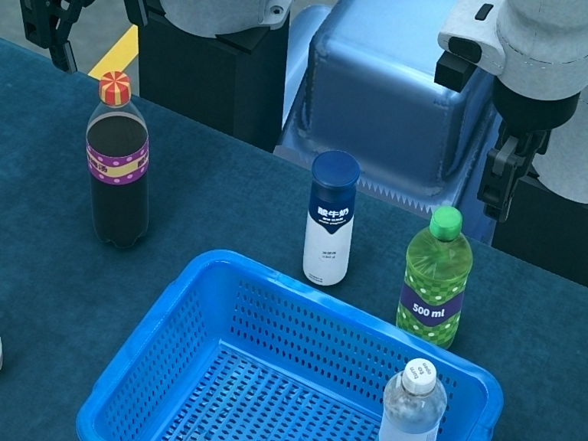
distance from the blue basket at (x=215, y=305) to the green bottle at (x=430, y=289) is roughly 0.23m
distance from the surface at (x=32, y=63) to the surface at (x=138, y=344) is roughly 0.50m
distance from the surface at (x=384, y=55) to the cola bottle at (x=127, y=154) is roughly 0.42m
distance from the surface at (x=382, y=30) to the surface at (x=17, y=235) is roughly 0.51m
